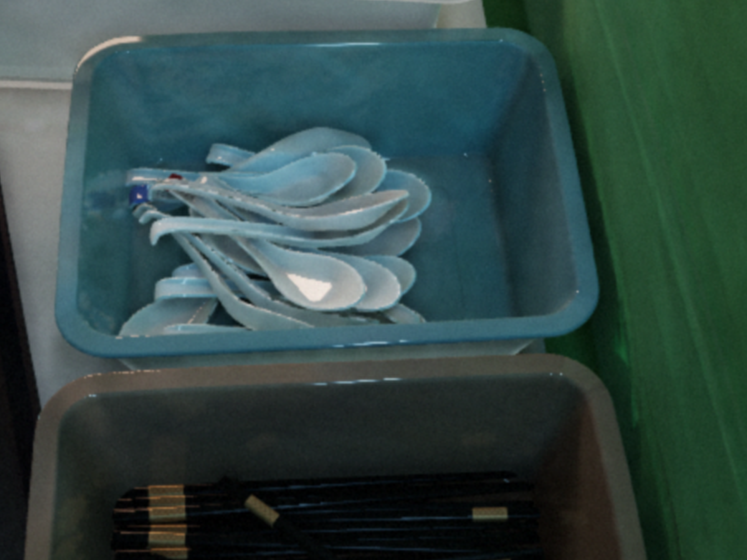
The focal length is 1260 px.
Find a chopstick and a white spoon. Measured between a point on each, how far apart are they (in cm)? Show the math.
Chopstick: at (418, 516), depth ≈ 71.2 cm
White spoon: at (309, 284), depth ≈ 75.8 cm
Gap in the image plane ≈ 14.4 cm
Depth gap = 75.8 - 71.2 = 4.6 cm
Distance = √(gap in the image plane² + depth gap²) = √(14.4² + 4.6²) = 15.1 cm
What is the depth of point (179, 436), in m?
0.69
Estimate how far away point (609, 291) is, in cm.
74.8
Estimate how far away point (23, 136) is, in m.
0.87
